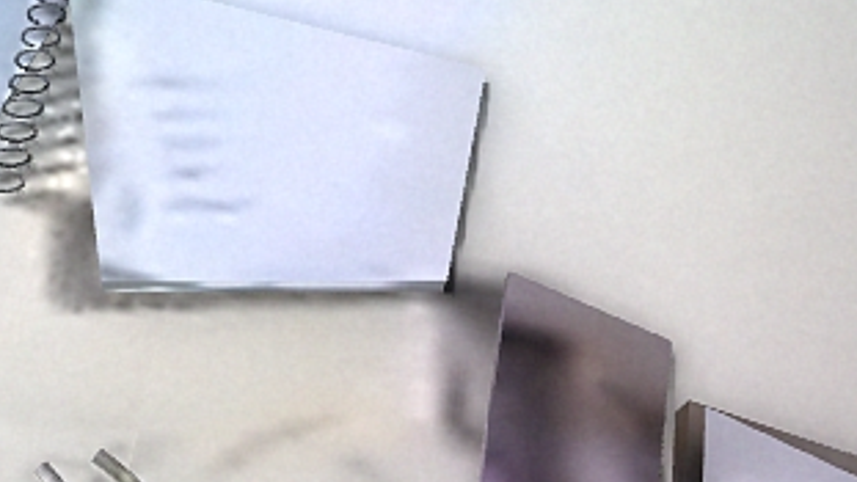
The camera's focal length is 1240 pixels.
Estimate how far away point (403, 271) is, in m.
0.51
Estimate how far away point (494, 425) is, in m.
0.48
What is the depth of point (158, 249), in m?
0.50
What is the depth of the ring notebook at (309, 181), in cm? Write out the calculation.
Actual span ≈ 16.0 cm
Endpoints: (85, 128), (457, 217)
Apparent span = √((457 - 85)² + (217 - 128)²) = 382 px
Depth = focal length × actual span / apparent span = 1240 × 16.0 / 382 = 51.9 cm
